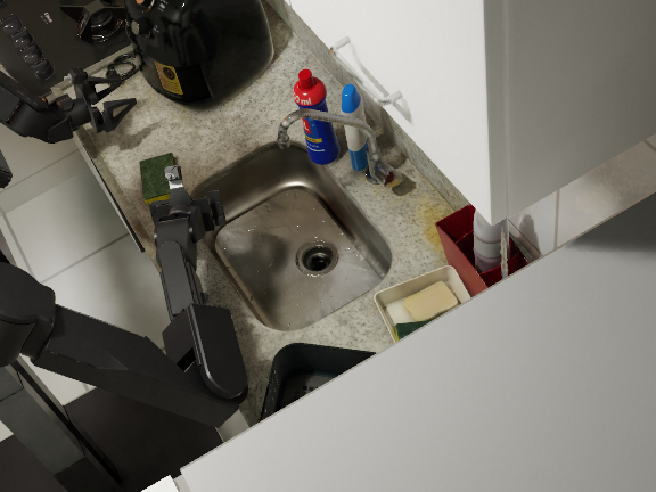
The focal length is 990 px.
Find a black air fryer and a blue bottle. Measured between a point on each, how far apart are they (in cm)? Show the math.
Black air fryer: pixel (223, 30), depth ≈ 205.2 cm
Blue bottle: pixel (313, 130), depth ≈ 192.9 cm
Gap in the image plane ≈ 28.3 cm
Depth gap = 205.2 − 192.9 = 12.3 cm
Total distance = √(gap in the image plane² + depth gap²) = √(28.3² + 12.3²) = 30.9 cm
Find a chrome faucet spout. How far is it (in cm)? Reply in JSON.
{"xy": [322, 115], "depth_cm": 177.1}
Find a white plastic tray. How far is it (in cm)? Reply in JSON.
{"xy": [384, 300], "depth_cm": 178.1}
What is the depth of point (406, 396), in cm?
85.1
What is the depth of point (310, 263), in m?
2.089
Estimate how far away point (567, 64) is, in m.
0.779
